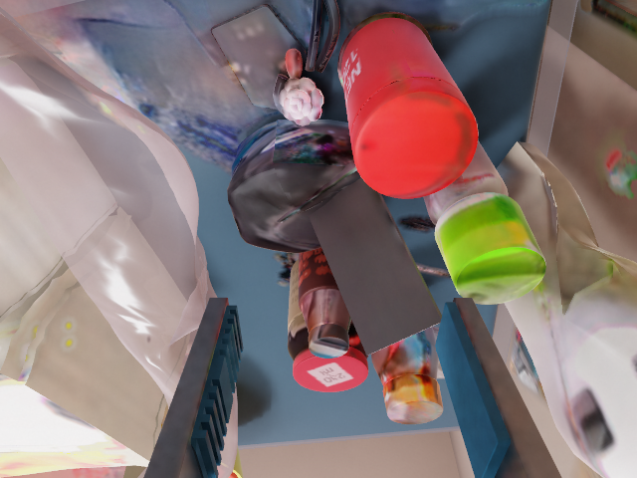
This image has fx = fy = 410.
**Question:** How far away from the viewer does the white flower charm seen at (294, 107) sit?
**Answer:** 21.3 cm

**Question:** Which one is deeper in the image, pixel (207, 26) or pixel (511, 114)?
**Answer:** pixel (511, 114)

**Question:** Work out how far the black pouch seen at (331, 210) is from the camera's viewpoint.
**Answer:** 22.1 cm

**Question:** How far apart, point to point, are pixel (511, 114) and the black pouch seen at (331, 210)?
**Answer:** 12.3 cm

